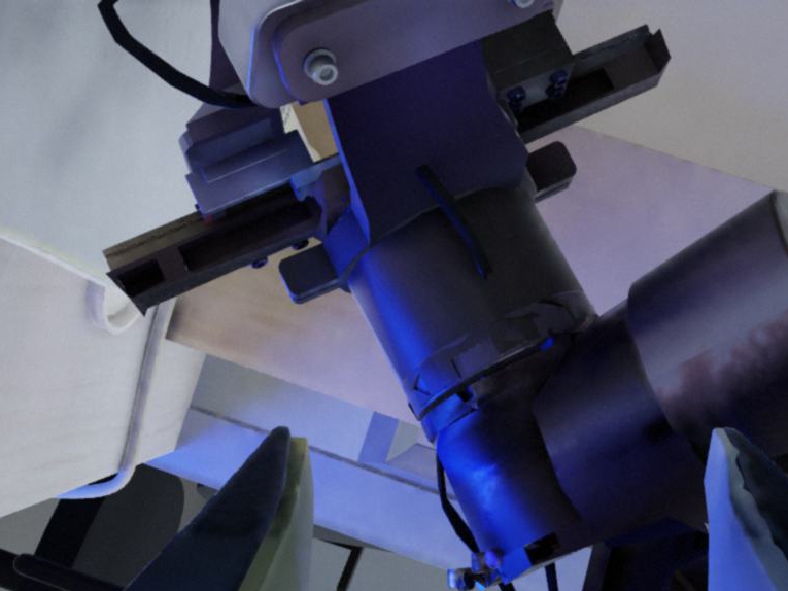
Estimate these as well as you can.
**What is the fingertip distance to the surface at (192, 176)? (in millimeters) Digits only.**
195

**Forward gap along the tool axis between gripper tips and the surface at (28, 351)? (in millimeters) Digits only.**
306

**left or right of the gripper, the surface at (28, 351)?**
left

